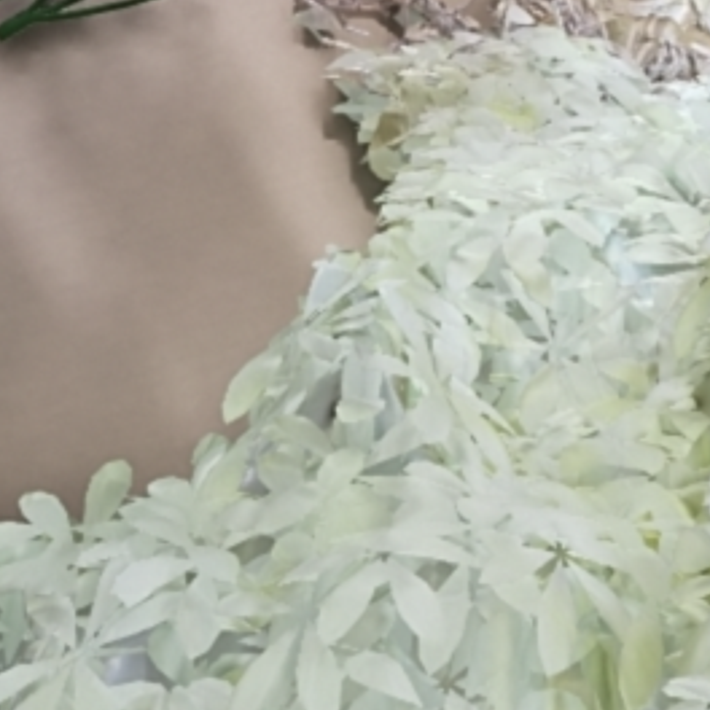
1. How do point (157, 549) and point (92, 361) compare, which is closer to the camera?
point (157, 549)
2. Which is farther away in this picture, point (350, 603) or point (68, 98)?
point (68, 98)
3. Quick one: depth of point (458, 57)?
526 mm
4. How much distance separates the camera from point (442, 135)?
486 mm
